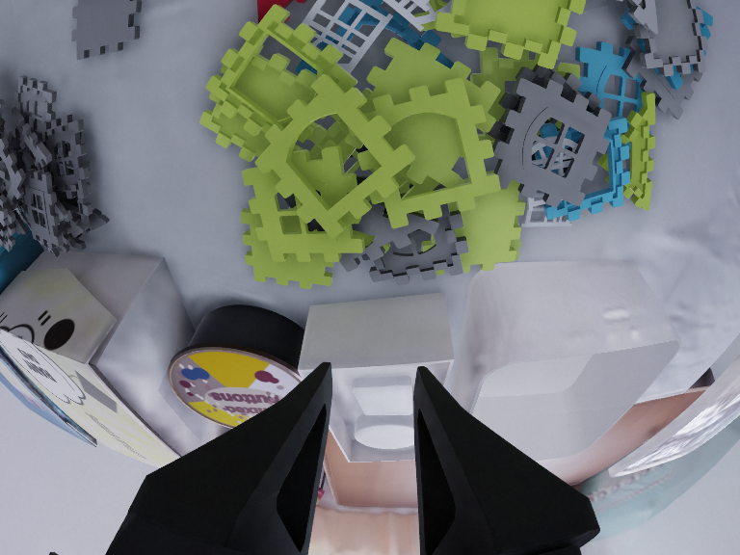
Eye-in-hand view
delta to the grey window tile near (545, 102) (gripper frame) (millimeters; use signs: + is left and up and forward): [-68, 99, 43]
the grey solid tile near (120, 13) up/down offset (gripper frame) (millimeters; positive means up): 160
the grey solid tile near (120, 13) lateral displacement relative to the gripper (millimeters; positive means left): 126
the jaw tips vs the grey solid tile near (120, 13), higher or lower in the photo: lower
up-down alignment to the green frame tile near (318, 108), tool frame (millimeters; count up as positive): 90
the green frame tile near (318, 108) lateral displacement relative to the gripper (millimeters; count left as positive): 23
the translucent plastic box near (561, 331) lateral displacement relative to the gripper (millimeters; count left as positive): -97
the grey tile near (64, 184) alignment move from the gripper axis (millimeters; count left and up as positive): [202, 76]
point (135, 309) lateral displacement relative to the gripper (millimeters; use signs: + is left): 144
